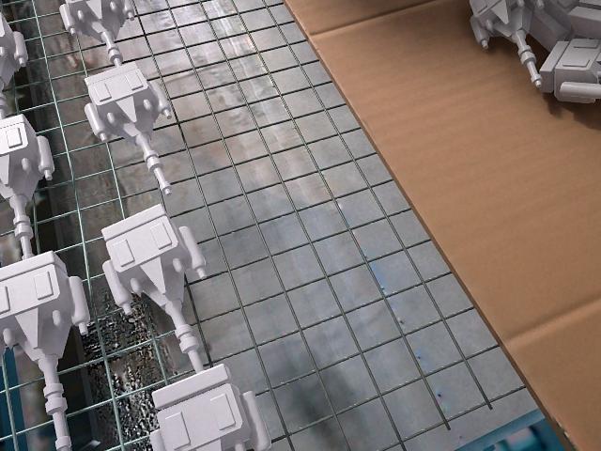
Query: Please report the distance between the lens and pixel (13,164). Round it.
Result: about 20 cm
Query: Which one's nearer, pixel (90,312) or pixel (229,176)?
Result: pixel (90,312)
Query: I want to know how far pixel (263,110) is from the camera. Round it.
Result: about 30 cm
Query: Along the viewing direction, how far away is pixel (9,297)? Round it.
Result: about 17 cm
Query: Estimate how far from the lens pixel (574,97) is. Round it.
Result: about 23 cm
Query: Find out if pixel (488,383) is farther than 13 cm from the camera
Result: yes
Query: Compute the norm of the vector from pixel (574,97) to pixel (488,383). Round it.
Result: about 13 cm
